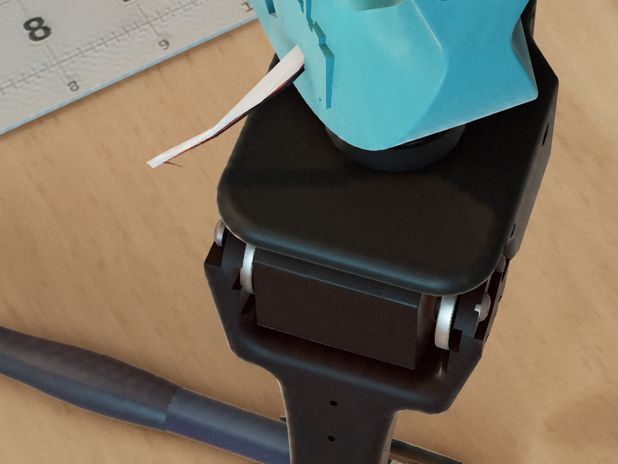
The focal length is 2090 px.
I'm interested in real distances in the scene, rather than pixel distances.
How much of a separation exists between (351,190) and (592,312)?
0.153 metres

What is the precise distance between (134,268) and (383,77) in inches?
7.71

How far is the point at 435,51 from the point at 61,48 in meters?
0.245

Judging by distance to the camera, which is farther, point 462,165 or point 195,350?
point 195,350

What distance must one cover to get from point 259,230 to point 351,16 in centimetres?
4.6

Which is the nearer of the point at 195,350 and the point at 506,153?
the point at 506,153

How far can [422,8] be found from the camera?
28.1cm

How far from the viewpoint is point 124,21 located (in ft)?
1.736

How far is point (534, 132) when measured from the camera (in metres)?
0.345

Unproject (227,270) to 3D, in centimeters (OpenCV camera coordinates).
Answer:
(-1.3, 0.6, 34.6)

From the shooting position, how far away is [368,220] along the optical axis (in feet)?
1.098

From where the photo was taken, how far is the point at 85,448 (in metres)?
0.464

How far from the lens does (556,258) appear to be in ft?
1.594

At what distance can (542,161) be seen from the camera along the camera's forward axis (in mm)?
359

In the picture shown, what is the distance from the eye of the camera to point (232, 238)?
13.58 inches

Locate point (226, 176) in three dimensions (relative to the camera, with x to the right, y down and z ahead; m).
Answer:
(-0.013, -0.009, 0.341)

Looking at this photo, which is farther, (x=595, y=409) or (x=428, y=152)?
(x=595, y=409)
